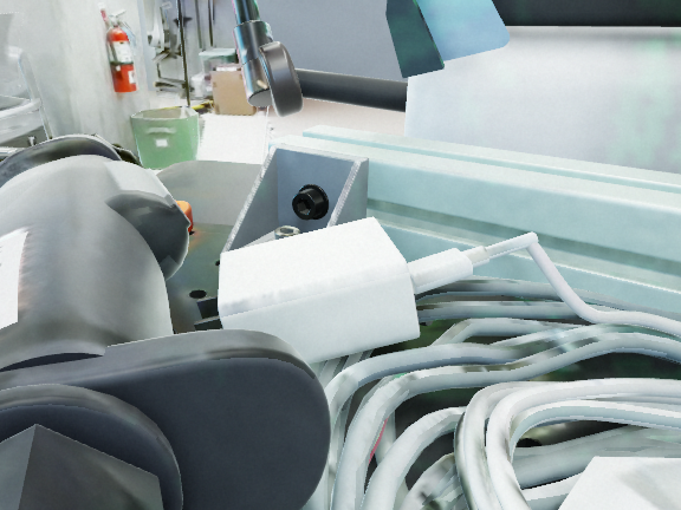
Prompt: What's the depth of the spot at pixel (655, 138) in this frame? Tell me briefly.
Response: 9.8in from the camera.

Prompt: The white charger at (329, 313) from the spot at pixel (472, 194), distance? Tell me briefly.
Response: Estimated: 3.0in.

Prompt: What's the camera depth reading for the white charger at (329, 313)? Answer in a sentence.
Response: The depth is 5.4in.

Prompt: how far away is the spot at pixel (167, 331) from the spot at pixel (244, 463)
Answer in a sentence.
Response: The distance is about 1.2in.

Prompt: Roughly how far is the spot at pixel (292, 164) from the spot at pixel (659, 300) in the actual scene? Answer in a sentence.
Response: I get 5.0in.

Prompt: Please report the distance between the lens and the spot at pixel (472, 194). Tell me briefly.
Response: Depth: 7.3in.

